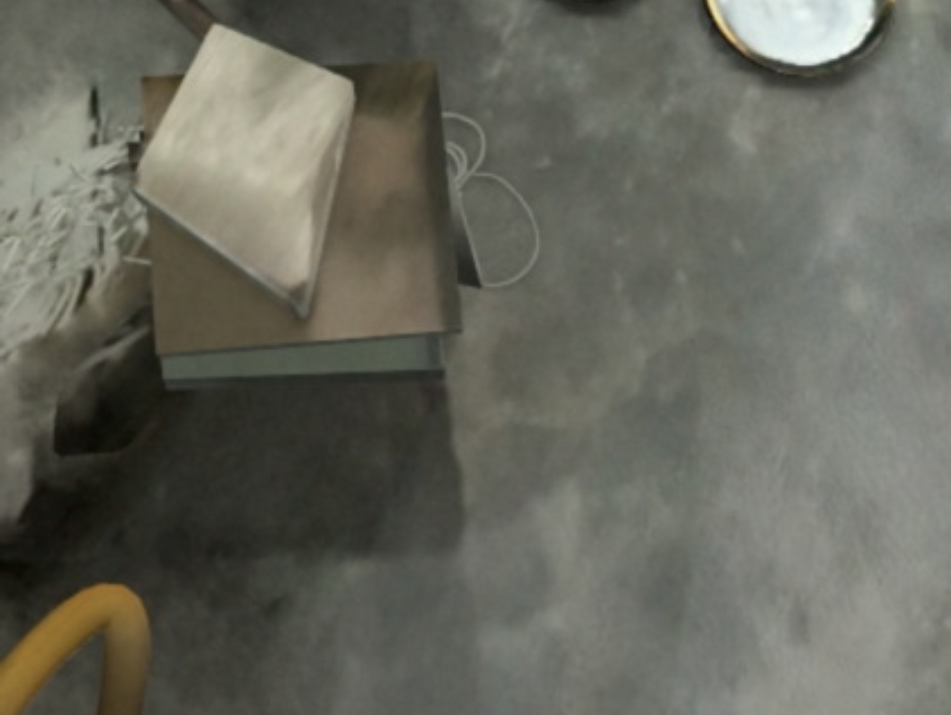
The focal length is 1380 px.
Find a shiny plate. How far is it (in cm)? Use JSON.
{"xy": [821, 7], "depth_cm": 220.9}
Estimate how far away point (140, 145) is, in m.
1.824
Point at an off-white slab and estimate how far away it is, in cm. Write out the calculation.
Pixel: (264, 165)
Edge pixels: (214, 256), (310, 63)
Apparent span = sqrt((310 - 214)**2 + (256 - 63)**2) = 216 px
Actual span ~ 27.8 cm
Depth = focal length * actual span / apparent span = 1380 * 27.8 / 216 = 177.6 cm
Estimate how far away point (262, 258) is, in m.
1.697
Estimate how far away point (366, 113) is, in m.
1.811
